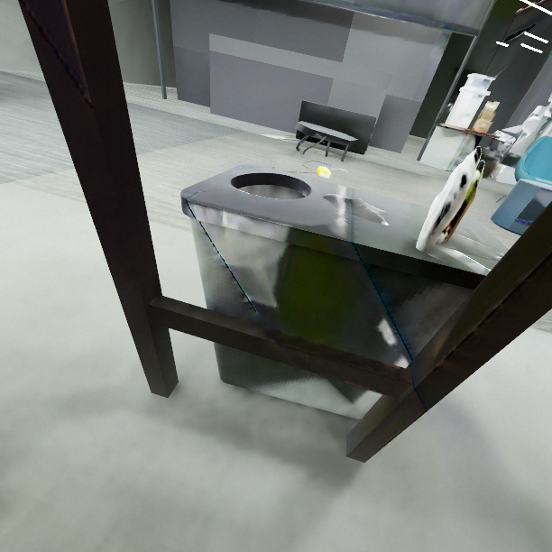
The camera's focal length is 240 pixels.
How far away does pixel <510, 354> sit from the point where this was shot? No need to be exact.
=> About 95 cm
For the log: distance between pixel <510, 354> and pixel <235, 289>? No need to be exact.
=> About 120 cm
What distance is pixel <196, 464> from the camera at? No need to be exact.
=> About 50 cm
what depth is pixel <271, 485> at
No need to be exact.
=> About 49 cm
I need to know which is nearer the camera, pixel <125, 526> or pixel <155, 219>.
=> Pixel <125, 526>
